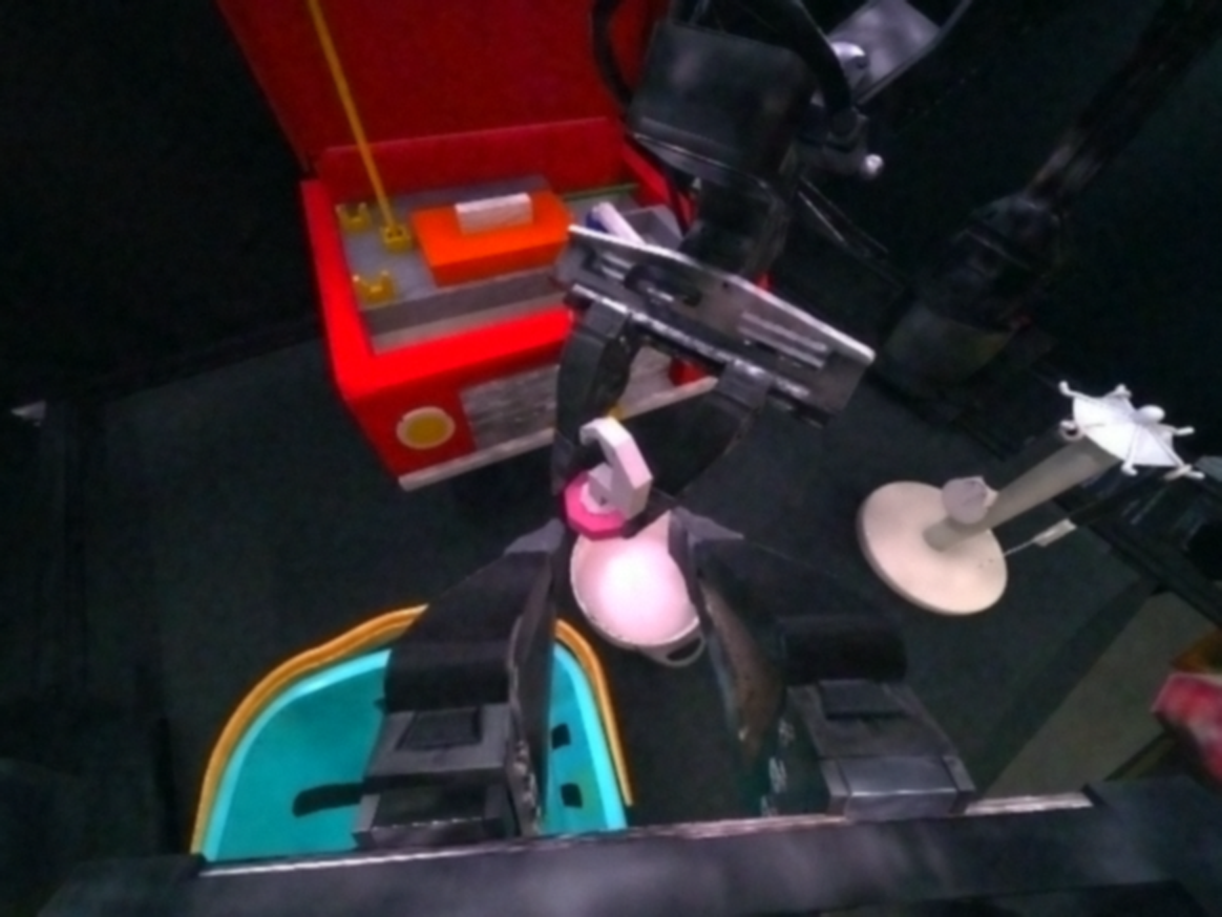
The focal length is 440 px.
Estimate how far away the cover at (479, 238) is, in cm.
34.3
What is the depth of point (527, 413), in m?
0.385
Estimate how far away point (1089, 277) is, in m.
0.568
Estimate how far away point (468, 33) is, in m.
0.322
